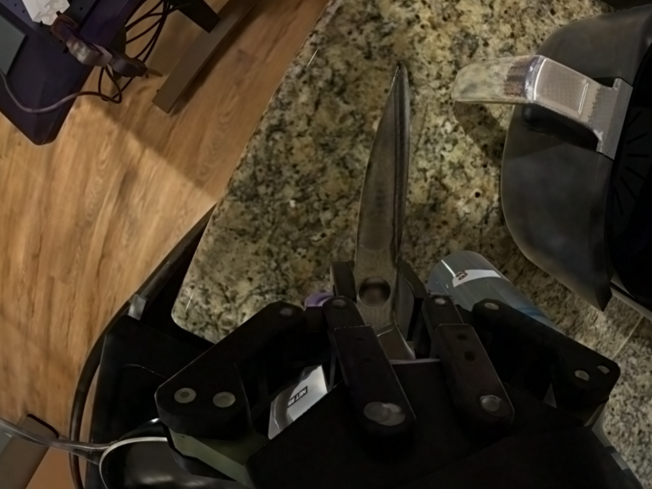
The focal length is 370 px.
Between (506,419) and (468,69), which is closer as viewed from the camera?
(506,419)

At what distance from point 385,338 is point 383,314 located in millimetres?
12

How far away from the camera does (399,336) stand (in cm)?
17.0

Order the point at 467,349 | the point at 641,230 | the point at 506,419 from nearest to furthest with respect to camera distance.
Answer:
1. the point at 506,419
2. the point at 467,349
3. the point at 641,230

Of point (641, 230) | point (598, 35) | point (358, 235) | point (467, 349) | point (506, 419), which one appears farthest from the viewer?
point (641, 230)

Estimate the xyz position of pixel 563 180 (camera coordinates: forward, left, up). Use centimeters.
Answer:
(20.7, -15.7, 4.2)

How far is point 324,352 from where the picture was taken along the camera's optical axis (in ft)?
0.404

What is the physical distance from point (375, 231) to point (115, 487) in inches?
19.10

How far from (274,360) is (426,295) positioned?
6.2 cm

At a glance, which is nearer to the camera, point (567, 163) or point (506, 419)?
point (506, 419)

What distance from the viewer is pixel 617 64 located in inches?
6.19

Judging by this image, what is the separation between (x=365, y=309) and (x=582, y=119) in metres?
0.163

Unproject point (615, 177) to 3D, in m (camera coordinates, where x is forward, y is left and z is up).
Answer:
(0.174, -0.176, 0.041)

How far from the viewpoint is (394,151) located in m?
0.145

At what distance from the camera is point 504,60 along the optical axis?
194mm

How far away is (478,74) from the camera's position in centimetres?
22.4

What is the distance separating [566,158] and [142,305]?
43.2cm

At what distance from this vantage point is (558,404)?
8.5cm

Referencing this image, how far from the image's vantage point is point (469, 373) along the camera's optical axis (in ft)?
0.273

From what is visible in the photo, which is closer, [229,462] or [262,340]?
[229,462]

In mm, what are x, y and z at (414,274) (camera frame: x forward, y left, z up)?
(155, -38, -13)

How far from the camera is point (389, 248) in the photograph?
0.521 ft

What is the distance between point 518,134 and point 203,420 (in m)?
0.300
